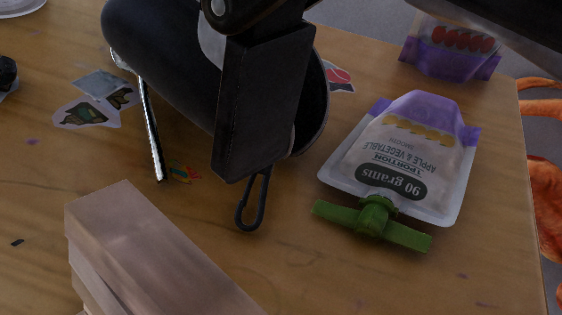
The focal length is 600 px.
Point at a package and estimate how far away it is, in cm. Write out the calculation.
Pixel: (393, 160)
Edge pixels: (353, 129), (469, 172)
Size in the image = √((469 − 353)² + (172 − 129)²) = 124 px
True size ≈ 7.5 cm
Distance from the camera = focal length × true size / size in the image = 600 × 7.5 / 124 = 36.3 cm
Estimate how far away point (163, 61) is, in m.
0.335
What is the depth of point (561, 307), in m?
1.023
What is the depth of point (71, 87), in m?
0.403
